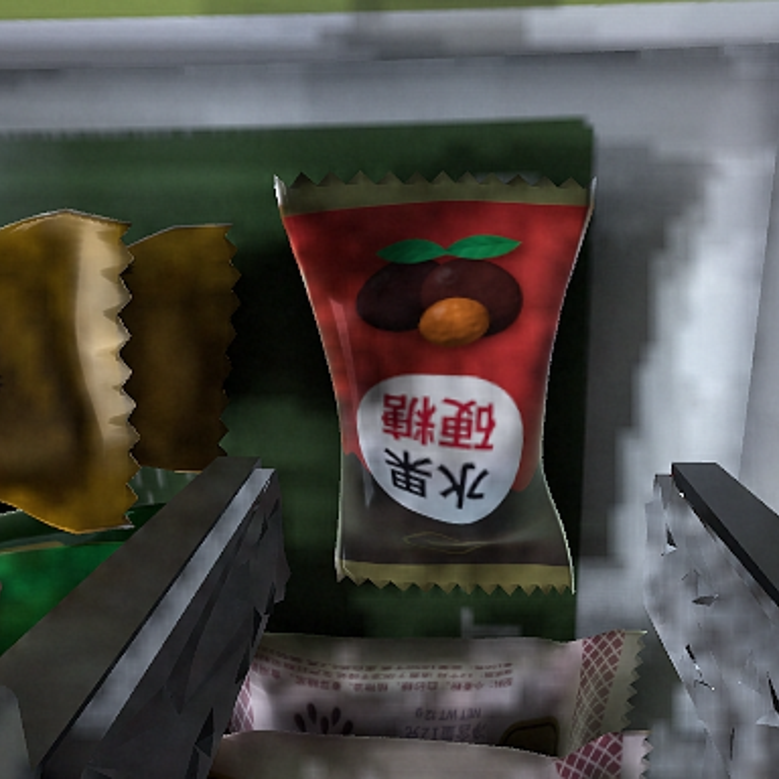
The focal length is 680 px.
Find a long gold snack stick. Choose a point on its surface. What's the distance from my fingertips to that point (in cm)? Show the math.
Where the fingertips would meet: at (463, 535), depth ≈ 7.1 cm
Long gold snack stick: at (45, 439), depth ≈ 8.0 cm
Ahead = object depth - fingertip depth = 8.0 - 7.1 = 0.9 cm
Right of the fingertips ≈ -4.9 cm
Down from the fingertips ≈ -0.9 cm
Total distance = sqrt(ahead^2 + right^2 + down^2) = sqrt(0.9^2 + (-4.9)^2 + (-0.9)^2) = 5.1 cm
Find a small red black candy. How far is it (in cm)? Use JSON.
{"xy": [386, 264], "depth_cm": 9.4}
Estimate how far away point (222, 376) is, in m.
0.10
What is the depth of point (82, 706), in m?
0.04
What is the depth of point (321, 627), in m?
0.13
